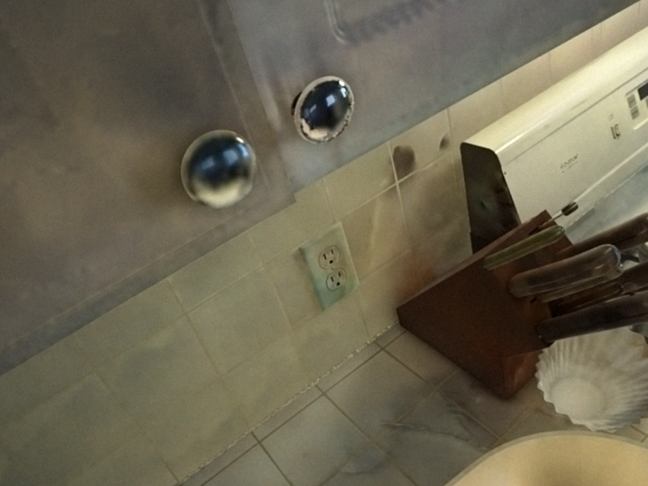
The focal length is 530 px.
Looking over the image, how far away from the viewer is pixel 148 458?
2.154 ft

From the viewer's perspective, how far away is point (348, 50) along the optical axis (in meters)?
0.26

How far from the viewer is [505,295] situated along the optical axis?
550 mm

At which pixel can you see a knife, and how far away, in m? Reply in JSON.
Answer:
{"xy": [552, 328], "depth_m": 0.516}

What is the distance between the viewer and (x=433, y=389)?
0.71 meters

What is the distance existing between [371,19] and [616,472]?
11.12 inches

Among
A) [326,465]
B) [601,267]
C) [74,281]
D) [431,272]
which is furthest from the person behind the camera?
[431,272]

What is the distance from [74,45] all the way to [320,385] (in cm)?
64.7

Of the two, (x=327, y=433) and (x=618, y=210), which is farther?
(x=618, y=210)

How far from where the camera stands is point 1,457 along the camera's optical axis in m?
0.55

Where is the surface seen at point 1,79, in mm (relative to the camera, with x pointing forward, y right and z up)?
(184, -110, 56)

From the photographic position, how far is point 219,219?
0.25 metres

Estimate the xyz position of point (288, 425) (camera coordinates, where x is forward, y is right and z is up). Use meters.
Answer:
(0.726, -0.049, -0.251)

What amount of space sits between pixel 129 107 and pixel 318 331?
57.0cm

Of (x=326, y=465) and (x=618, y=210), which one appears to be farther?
(x=618, y=210)

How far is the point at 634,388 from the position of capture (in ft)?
1.98

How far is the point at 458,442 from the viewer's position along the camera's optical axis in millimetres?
636

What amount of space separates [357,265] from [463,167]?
0.678 feet
